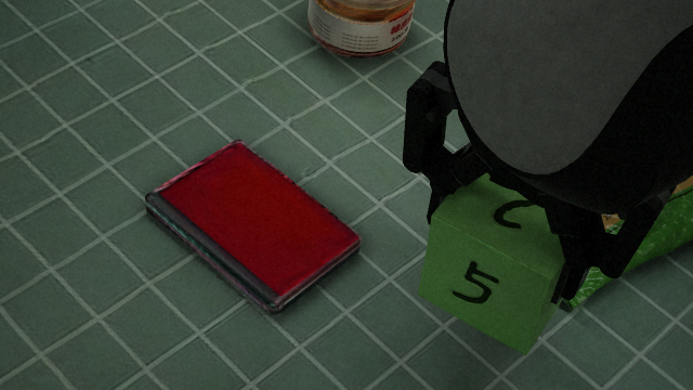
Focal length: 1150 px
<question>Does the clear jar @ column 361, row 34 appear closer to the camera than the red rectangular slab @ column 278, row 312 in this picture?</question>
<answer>No.</answer>
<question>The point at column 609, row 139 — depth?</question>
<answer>Roughly 31.9 cm.</answer>
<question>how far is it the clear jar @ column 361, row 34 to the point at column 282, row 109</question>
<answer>Roughly 8.1 cm in a straight line.</answer>
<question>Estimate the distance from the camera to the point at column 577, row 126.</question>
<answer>That's 32.1 cm.</answer>
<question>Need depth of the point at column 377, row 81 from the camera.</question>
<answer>It's roughly 84.7 cm from the lens.</answer>
